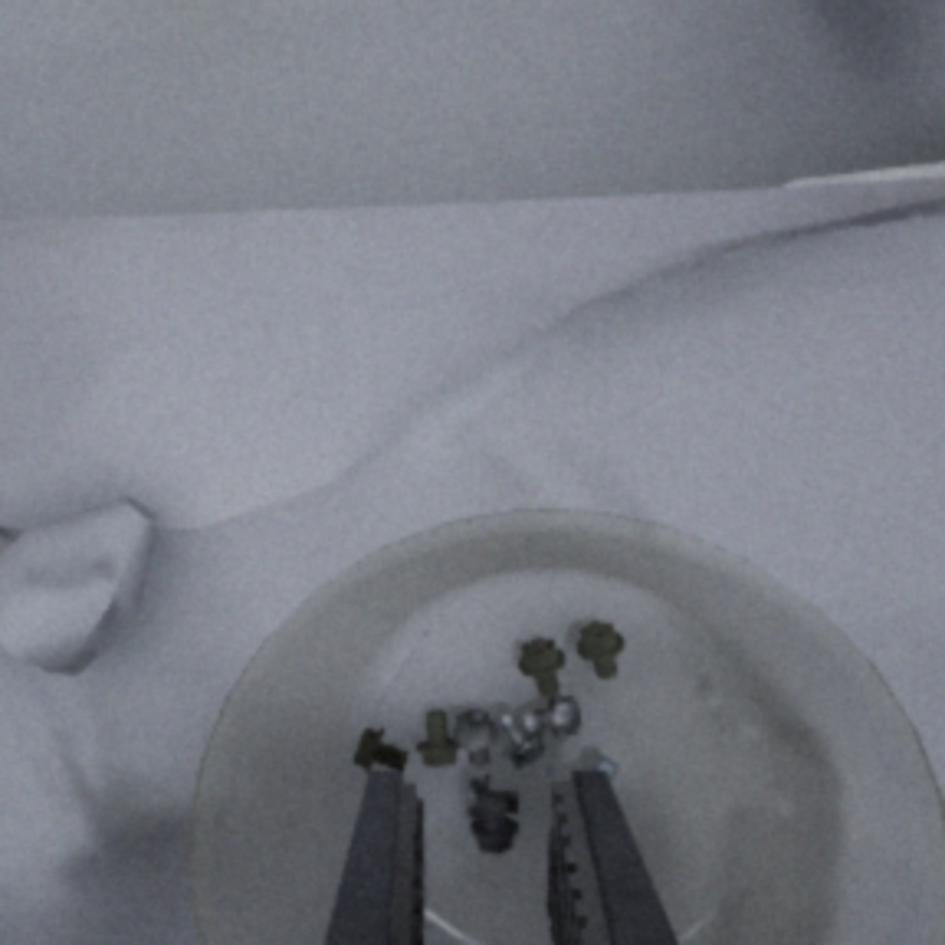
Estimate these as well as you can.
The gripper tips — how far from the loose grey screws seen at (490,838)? Around 0.8 centimeters
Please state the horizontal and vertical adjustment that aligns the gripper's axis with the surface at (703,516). Right: 3.5 centimeters, then up: 4.0 centimeters
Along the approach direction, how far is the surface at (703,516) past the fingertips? Around 2.9 centimeters
